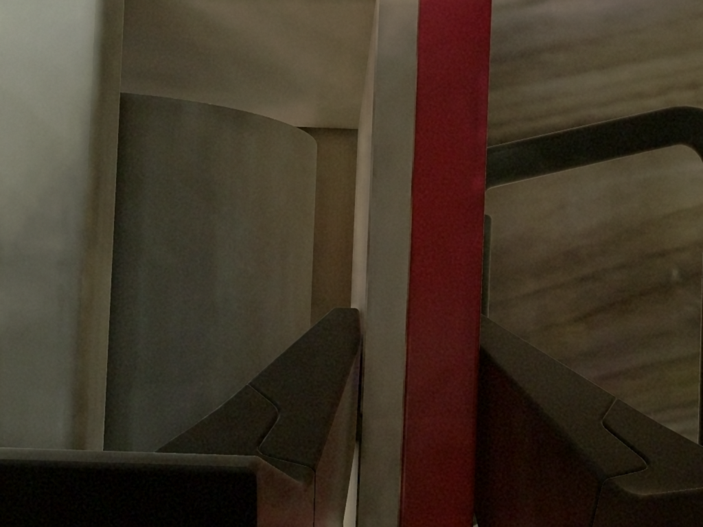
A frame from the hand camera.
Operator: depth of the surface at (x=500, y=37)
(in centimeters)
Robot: The camera is 19 cm from the surface at (x=500, y=37).
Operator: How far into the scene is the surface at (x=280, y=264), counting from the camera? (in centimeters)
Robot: 12 cm from the camera.
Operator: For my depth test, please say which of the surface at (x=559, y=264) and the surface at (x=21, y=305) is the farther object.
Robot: The farther one is the surface at (x=559, y=264).
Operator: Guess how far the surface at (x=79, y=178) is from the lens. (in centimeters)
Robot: Roughly 8 cm from the viewpoint.
